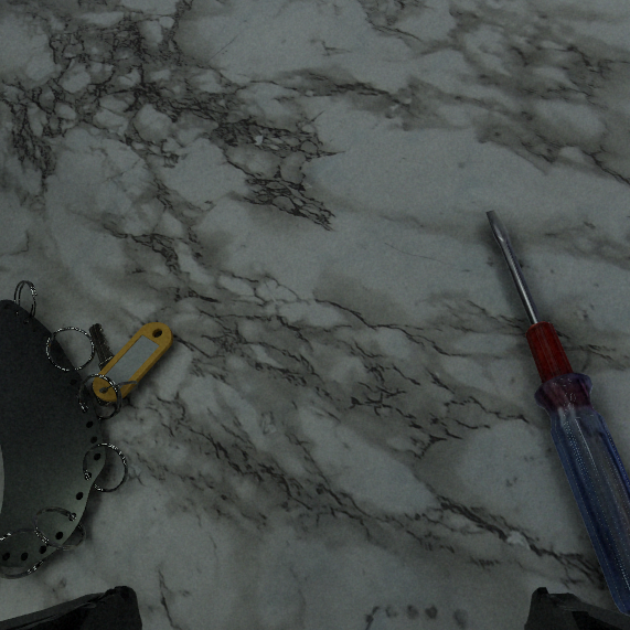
> How far should the hand move laterally to line up with the flat ring shaped plate located at <23, 365>?
A. left: 0.178 m
B. right: 0.178 m
A
> the spot at <451, 383> less than 0.2 m from the end effector fingertips
A. Yes
B. No
A
> how much further does the gripper need to advance to be level with the flat ring shaped plate located at <23, 365>
A. 0.186 m
B. 0.359 m
A
